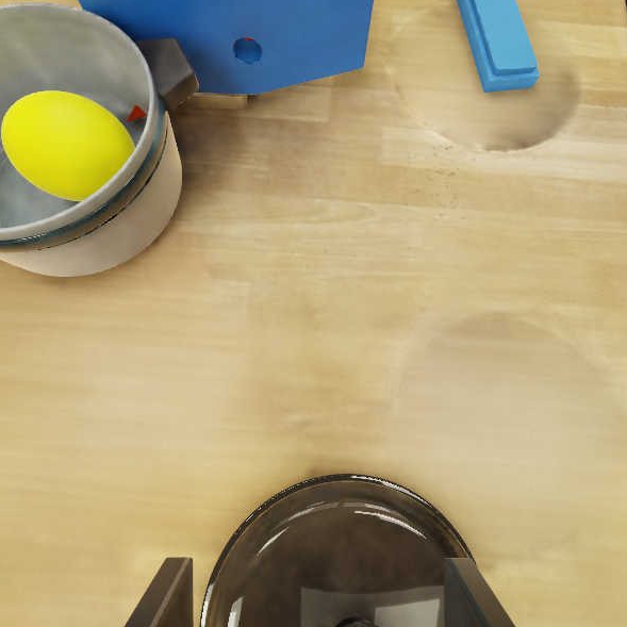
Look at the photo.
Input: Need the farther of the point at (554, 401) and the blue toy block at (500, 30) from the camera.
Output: the blue toy block at (500, 30)
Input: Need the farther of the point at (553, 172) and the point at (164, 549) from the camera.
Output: the point at (553, 172)
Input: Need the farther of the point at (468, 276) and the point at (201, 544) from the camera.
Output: the point at (468, 276)
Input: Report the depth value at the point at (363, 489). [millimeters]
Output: about 178 millimetres
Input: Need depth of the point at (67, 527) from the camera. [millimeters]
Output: about 191 millimetres
